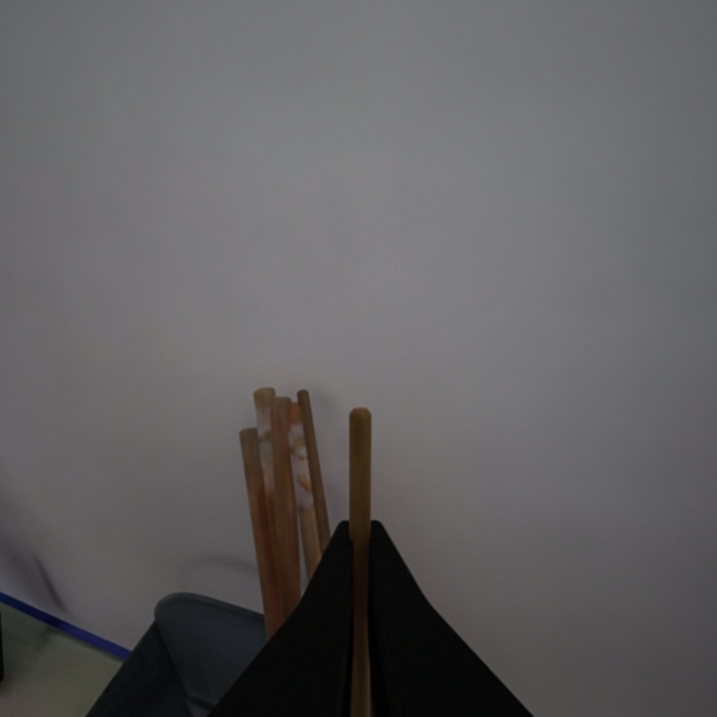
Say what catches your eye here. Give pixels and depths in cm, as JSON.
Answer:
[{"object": "wooden chopstick", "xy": [305, 412], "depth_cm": 15.1}, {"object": "standing chopstick", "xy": [284, 465], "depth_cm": 15.4}]

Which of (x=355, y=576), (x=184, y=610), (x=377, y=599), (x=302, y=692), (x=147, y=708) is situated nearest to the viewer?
(x=302, y=692)

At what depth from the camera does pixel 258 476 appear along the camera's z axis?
165 mm

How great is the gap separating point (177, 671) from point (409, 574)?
246 mm

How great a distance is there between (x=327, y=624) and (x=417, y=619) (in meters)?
0.013

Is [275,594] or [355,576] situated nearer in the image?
[355,576]

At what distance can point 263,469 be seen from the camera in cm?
15.9

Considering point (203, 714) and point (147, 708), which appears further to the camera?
point (203, 714)

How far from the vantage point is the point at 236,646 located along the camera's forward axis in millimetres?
204

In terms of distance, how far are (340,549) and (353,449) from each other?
21 millimetres

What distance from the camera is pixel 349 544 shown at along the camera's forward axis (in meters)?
0.087

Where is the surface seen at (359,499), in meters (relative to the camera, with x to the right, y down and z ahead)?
(0.000, 0.027, 0.084)

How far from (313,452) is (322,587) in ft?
0.271

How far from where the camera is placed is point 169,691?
24.2cm

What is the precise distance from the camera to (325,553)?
84mm

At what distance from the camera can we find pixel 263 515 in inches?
6.51

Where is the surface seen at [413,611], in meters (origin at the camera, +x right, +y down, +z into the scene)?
(0.008, 0.038, 0.065)

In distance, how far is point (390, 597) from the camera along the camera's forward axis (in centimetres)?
6.8
